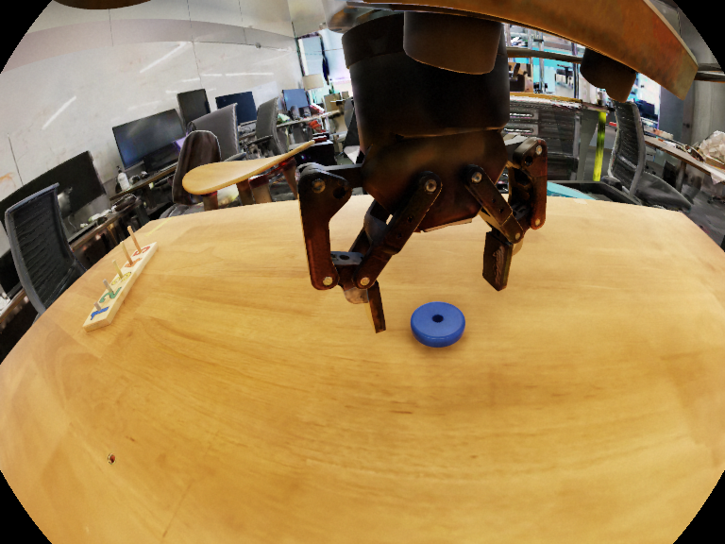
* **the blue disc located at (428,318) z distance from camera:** 18.8 centimetres
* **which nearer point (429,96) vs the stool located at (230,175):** Point (429,96)
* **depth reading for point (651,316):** 14.8 centimetres
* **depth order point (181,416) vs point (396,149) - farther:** Point (181,416)
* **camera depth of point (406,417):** 14.2 centimetres
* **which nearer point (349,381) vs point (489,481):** Point (489,481)
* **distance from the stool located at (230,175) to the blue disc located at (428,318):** 69.0 centimetres
